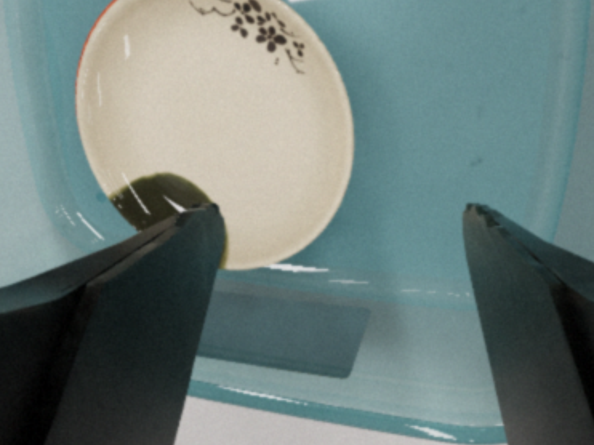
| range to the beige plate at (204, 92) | 26 centimeters |
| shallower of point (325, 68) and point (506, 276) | point (506, 276) |
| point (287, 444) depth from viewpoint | 37 centimeters |
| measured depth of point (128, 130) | 28 centimeters |
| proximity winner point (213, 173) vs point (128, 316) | point (128, 316) |
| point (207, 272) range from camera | 14 centimeters |
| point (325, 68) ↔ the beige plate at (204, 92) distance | 7 centimeters |
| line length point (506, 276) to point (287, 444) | 30 centimeters |
